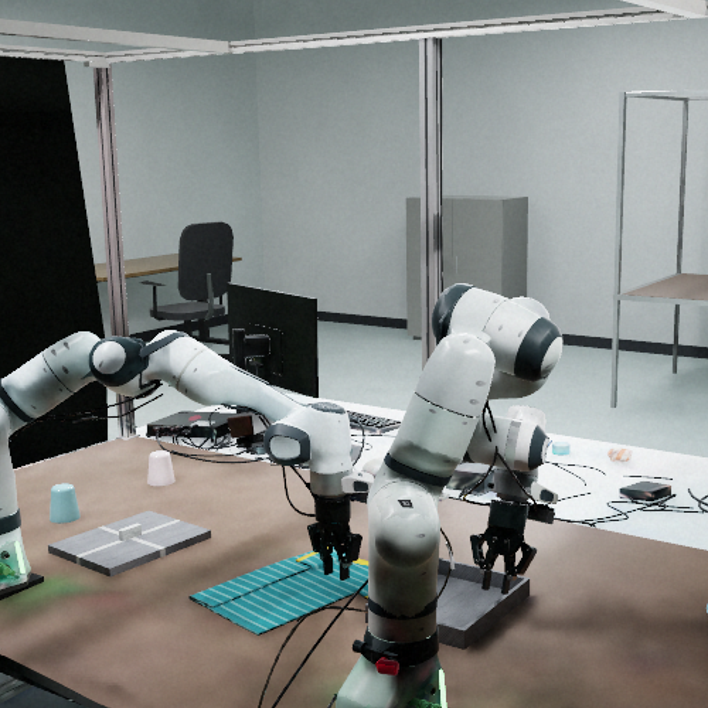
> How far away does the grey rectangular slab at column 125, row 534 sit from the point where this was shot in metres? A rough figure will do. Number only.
2.5
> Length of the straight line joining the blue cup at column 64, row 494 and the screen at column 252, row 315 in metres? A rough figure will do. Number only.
1.1
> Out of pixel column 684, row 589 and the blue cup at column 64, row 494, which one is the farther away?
blue cup at column 64, row 494
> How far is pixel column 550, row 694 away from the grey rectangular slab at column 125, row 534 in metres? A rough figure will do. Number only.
1.1
